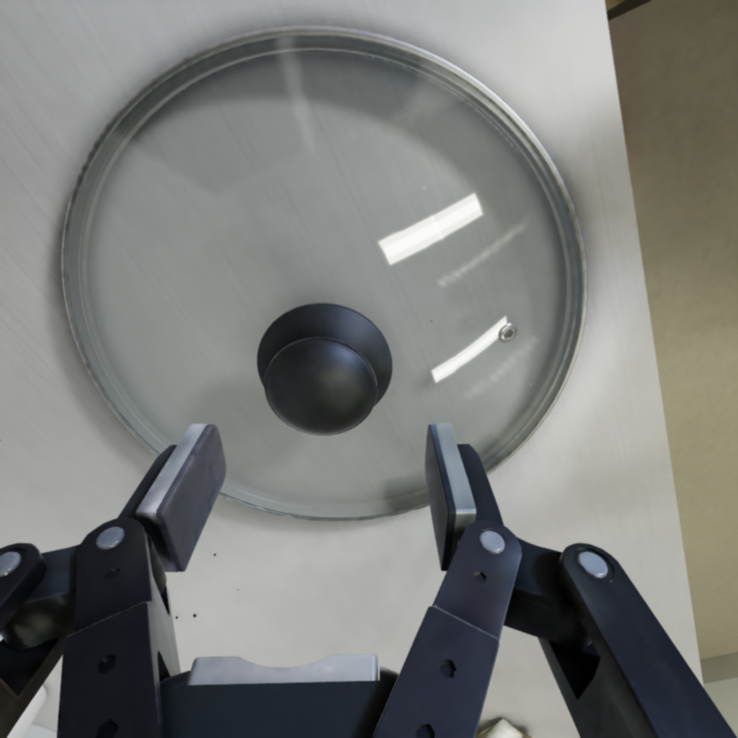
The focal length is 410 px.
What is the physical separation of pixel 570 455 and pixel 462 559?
199 mm

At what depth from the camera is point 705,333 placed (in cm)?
122.5

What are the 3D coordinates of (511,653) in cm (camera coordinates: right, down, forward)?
(12.5, 25.0, 36.5)

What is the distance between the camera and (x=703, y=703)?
0.06 m

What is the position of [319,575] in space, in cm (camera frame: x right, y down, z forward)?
(-3.7, 15.5, 31.2)

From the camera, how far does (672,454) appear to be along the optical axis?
1453mm

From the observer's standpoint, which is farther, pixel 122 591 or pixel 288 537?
pixel 288 537

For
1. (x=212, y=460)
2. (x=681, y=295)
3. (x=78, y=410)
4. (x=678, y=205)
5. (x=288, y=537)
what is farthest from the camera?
(x=681, y=295)

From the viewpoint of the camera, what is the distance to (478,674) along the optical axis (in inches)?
2.47

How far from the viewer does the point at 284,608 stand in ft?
1.09

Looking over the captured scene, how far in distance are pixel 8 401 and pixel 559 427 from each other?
31.7cm

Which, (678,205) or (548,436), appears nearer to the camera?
(548,436)

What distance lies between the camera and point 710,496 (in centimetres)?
155.4

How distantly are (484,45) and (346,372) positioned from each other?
13.3 centimetres

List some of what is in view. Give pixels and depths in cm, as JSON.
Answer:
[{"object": "glass lid", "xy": [364, 180], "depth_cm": 15.6}]

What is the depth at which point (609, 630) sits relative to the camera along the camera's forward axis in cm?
7.1

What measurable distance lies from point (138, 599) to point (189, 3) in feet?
0.63

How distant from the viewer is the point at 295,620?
34.0 centimetres
